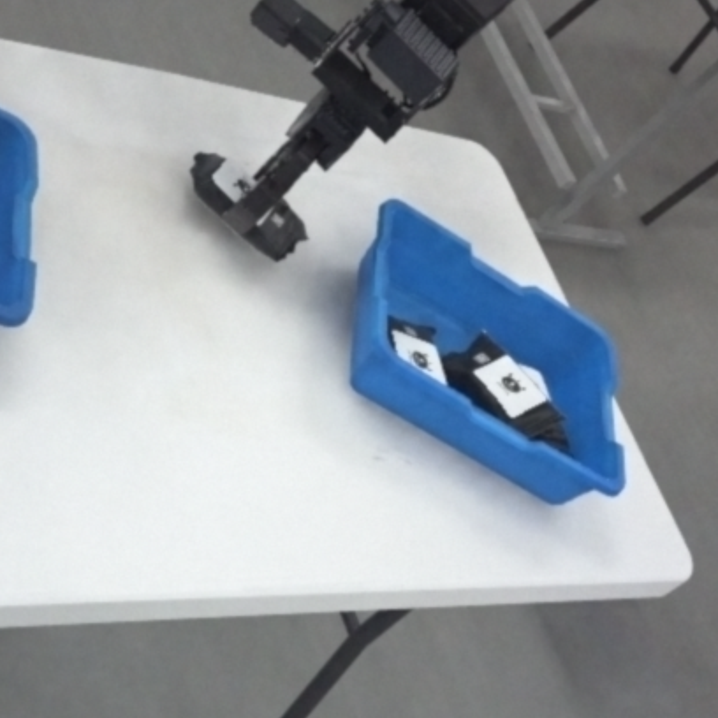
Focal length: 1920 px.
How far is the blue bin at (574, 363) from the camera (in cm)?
200.3
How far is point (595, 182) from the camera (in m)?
3.695
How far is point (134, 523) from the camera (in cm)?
158.5
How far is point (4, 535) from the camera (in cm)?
149.0
